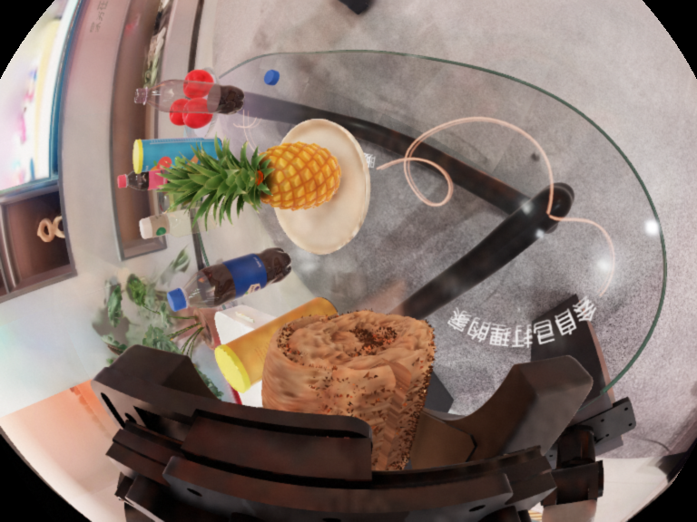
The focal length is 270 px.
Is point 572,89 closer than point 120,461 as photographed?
No

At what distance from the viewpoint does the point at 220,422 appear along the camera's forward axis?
0.116 feet

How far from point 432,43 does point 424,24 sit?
73 mm

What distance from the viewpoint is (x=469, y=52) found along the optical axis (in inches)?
19.41

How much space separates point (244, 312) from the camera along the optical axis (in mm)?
575

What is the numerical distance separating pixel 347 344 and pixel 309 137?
0.359 m

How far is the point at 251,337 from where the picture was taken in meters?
0.336

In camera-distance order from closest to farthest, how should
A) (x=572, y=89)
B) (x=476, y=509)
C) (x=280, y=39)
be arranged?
(x=476, y=509), (x=572, y=89), (x=280, y=39)

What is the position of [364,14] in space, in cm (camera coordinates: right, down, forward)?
(5.0, -78.5, 60.6)

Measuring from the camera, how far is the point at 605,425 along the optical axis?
0.207m

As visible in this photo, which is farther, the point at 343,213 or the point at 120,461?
the point at 343,213

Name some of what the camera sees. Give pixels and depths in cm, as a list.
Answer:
- dark cola bottle (245, 277): 39.3 cm
- clear bottle (193, 91): 35.7 cm
- potted plant (209, 337): 143.9 cm
- yellow pineapple (304, 169): 29.5 cm

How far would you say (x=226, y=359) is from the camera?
0.306 metres

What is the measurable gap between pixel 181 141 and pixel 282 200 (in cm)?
35.9

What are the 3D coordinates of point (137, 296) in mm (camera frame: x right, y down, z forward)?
(-1204, 204, 1211)

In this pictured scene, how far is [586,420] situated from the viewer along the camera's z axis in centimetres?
22.8

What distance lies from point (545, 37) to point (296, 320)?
0.789 m

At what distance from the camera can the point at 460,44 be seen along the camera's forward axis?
0.498 meters
